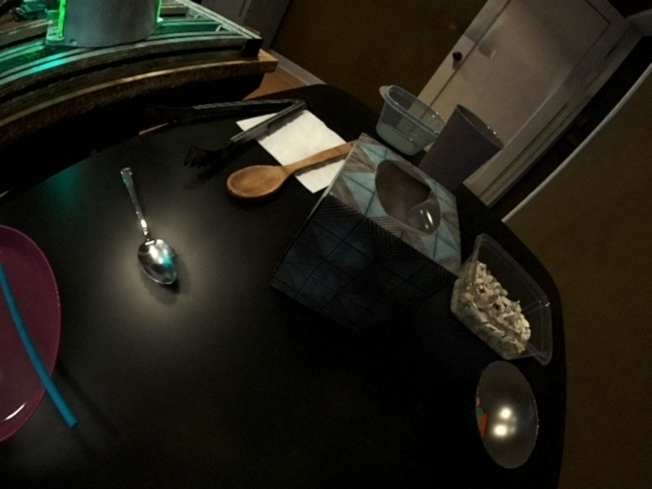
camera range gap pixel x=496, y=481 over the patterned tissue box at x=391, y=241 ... 1.8 inches.
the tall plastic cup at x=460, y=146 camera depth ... 15.0 inches.
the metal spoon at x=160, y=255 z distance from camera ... 9.7 inches.
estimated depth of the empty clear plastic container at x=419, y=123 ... 20.5 inches.
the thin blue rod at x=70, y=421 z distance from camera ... 4.6 inches.
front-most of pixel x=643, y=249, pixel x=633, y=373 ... Pixel x=633, y=373.
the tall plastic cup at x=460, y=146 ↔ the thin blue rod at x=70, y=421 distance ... 19.7 inches.
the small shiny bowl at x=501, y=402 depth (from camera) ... 11.6 inches.
